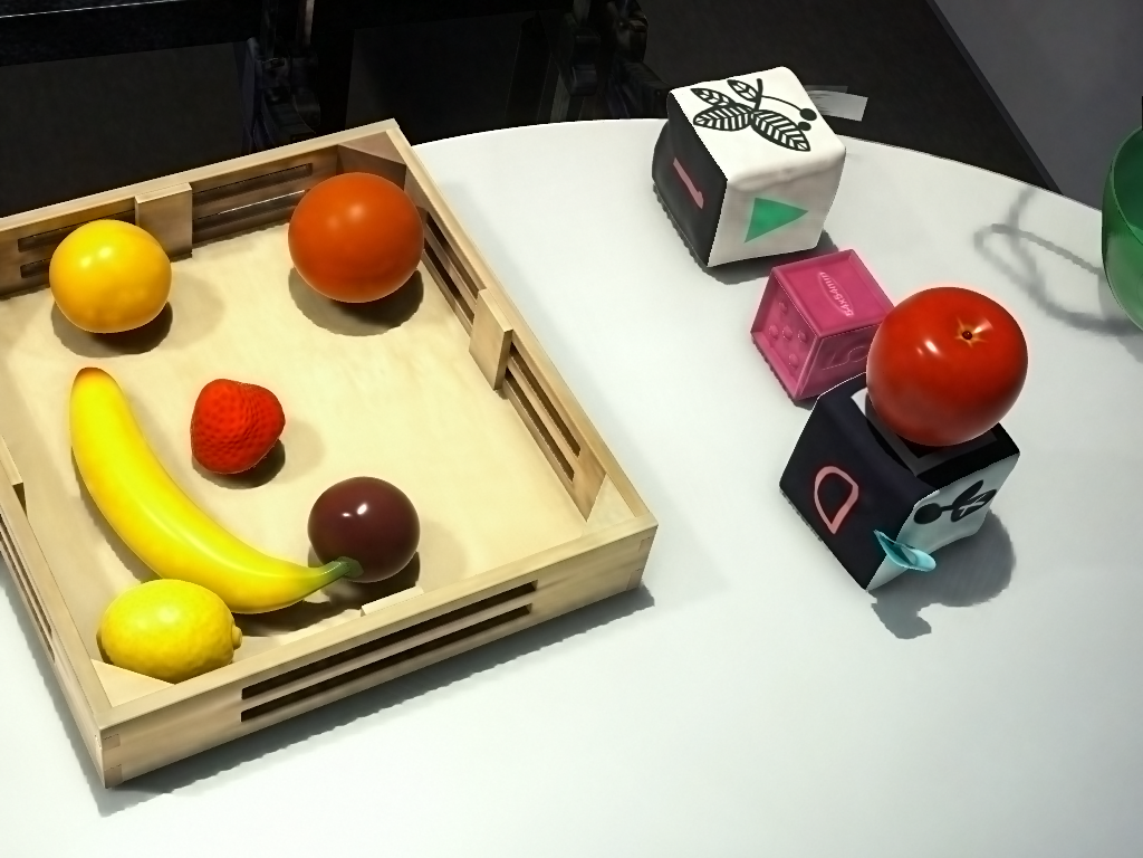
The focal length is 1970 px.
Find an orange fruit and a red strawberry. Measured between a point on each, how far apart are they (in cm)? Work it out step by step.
Orange fruit: at (372, 221), depth ≈ 102.5 cm
Red strawberry: at (247, 436), depth ≈ 96.6 cm
Gap across the image ≈ 12.5 cm
Depth gap = 102.5 − 96.6 = 5.9 cm
Distance = √(gap across the image² + depth gap²) = √(12.5² + 5.9²) = 13.8 cm
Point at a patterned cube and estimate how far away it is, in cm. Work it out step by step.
Location: (710, 155)
Edges: (717, 264), (777, 67)
Apparent span = √((777 − 717)² + (264 − 67)²) = 206 px
Real span ≈ 11.9 cm
Depth = focal length × real span / apparent span = 1970 × 11.9 / 206 = 113.8 cm
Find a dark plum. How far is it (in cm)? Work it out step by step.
Location: (372, 505)
Edges: (315, 554), (413, 505)
Apparent span = √((413 − 315)² + (554 − 505)²) = 110 px
Real span ≈ 5.2 cm
Depth = focal length × real span / apparent span = 1970 × 5.2 / 110 = 93.1 cm
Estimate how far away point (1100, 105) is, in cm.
222.8
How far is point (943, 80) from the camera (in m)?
2.44
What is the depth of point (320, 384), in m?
1.03
